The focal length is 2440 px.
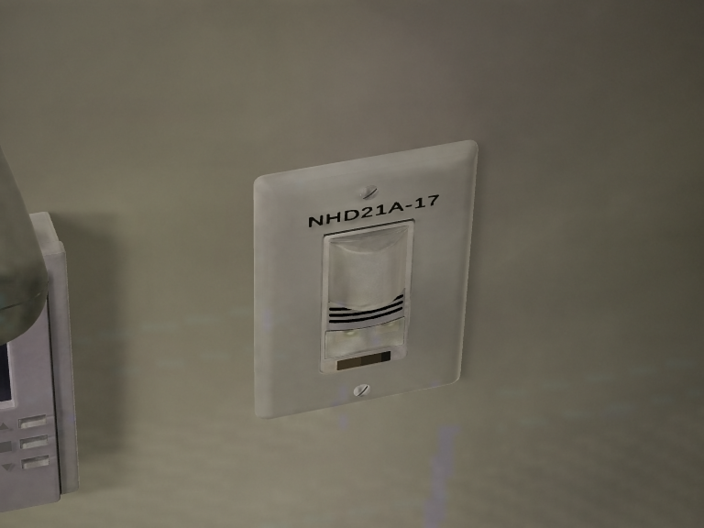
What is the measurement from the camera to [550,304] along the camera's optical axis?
2.947 feet

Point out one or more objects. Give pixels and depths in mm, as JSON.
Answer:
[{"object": "light switch button", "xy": [346, 347], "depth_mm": 872}]

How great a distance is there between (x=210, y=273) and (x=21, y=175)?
0.085 meters

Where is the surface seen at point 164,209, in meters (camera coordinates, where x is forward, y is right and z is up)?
(0.812, -0.062, 0.018)

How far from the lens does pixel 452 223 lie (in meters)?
0.846

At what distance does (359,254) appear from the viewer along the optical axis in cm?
83.3

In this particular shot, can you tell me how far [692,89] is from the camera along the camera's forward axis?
843 mm

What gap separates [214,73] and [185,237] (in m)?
0.070

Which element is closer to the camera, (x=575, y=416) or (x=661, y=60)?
(x=661, y=60)

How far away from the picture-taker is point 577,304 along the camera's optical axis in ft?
2.960

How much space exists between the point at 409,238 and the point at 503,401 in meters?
0.110

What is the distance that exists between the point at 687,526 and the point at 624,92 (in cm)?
25.1

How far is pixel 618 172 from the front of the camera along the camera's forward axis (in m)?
0.861

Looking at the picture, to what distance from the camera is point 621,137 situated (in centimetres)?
85.0

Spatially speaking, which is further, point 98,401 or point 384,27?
point 98,401

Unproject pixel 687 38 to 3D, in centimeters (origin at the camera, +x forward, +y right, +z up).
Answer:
(82.6, 11.3, 7.6)

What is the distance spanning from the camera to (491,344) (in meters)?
0.904

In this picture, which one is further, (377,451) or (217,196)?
(377,451)
